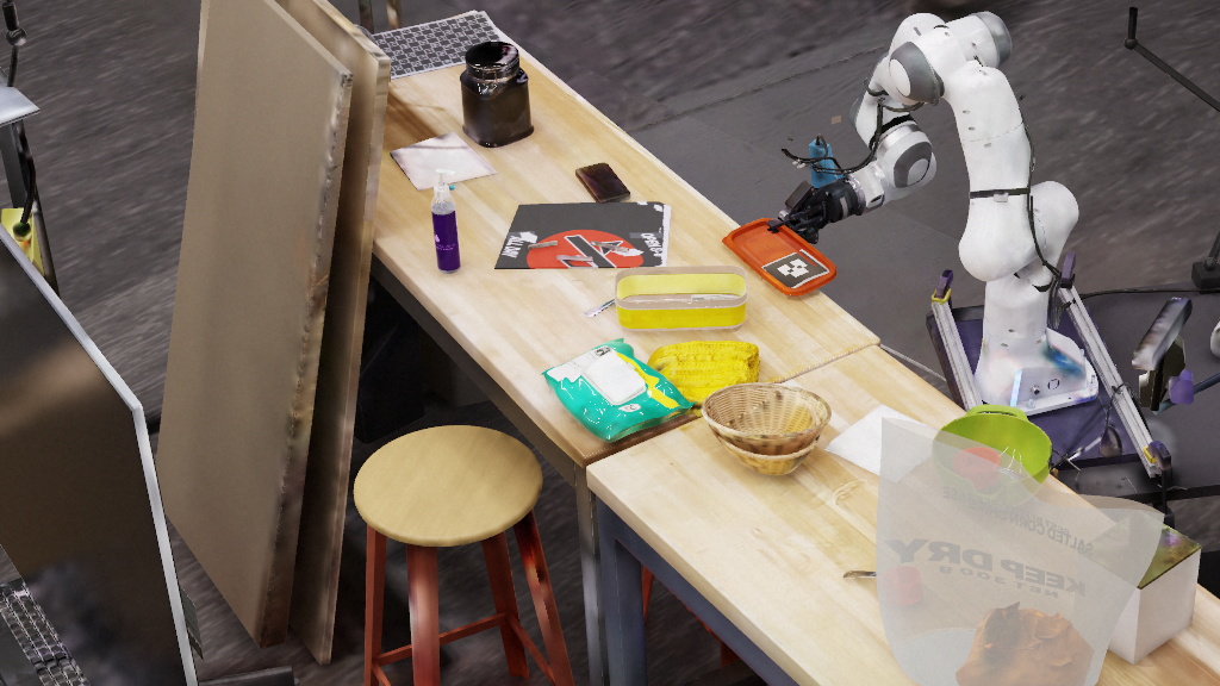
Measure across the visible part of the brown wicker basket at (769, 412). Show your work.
Real span ≈ 20.7 cm
Opposite edges: (701, 412), (826, 425)
Span in the image = √((826 - 701)² + (425 - 412)²) = 126 px
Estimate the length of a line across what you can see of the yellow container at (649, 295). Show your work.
Real span ≈ 23.3 cm
Opposite edges: (614, 298), (747, 298)
Span in the image = 747 - 614 = 133 px
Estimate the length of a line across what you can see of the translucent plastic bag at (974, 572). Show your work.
Real span ≈ 35.6 cm
Opposite edges: (875, 539), (1118, 620)
Span in the image = √((1118 - 875)² + (620 - 539)²) = 256 px
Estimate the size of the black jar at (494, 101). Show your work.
Real span ≈ 20.8 cm
Opposite edges: (488, 41), (500, 146)
Span in the image = √((500 - 488)² + (146 - 41)²) = 106 px
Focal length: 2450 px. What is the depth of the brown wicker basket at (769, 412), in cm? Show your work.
Depth = focal length · real span / span in the image = 2450 · 20.7 / 126 = 402.5 cm
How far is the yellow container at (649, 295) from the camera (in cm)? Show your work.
Depth = focal length · real span / span in the image = 2450 · 23.3 / 133 = 429.2 cm
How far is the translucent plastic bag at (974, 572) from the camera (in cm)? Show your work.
Depth = focal length · real span / span in the image = 2450 · 35.6 / 256 = 340.7 cm
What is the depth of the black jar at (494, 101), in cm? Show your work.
Depth = focal length · real span / span in the image = 2450 · 20.8 / 106 = 480.8 cm
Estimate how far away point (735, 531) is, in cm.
386.1
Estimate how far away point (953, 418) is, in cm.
407.5
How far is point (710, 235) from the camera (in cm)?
457.8
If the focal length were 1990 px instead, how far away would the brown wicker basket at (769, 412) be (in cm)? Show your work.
Depth = focal length · real span / span in the image = 1990 · 20.7 / 126 = 326.9 cm
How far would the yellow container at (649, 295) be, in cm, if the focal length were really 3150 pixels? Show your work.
Depth = focal length · real span / span in the image = 3150 · 23.3 / 133 = 551.8 cm
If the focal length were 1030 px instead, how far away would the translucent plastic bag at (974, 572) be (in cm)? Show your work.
Depth = focal length · real span / span in the image = 1030 · 35.6 / 256 = 143.2 cm
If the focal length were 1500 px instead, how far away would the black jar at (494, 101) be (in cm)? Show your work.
Depth = focal length · real span / span in the image = 1500 · 20.8 / 106 = 294.3 cm
